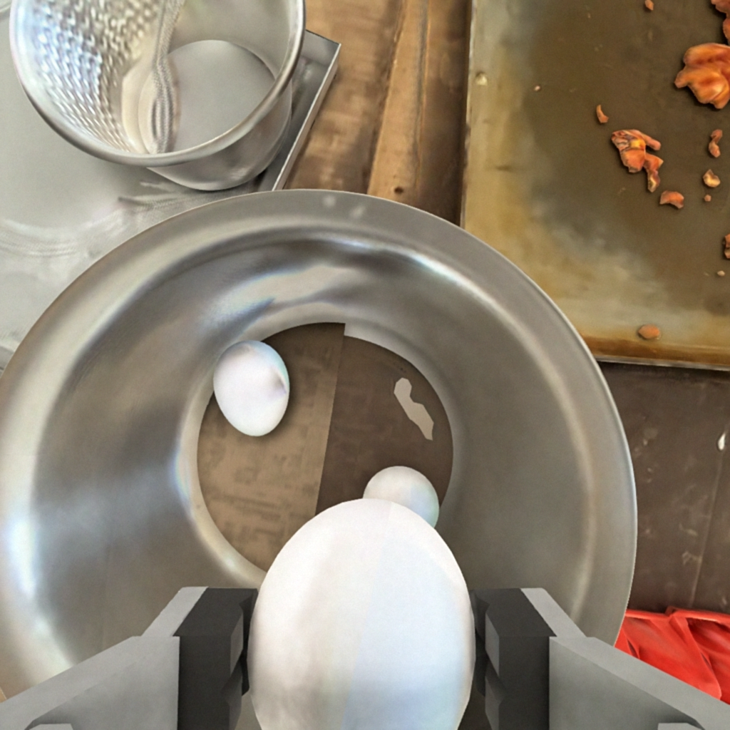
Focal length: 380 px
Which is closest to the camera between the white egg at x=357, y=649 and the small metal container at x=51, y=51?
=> The white egg, by the look of it.
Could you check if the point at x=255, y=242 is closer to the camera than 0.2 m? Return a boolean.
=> true
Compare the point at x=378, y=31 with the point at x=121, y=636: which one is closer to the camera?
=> Pretty sure it's the point at x=121, y=636.
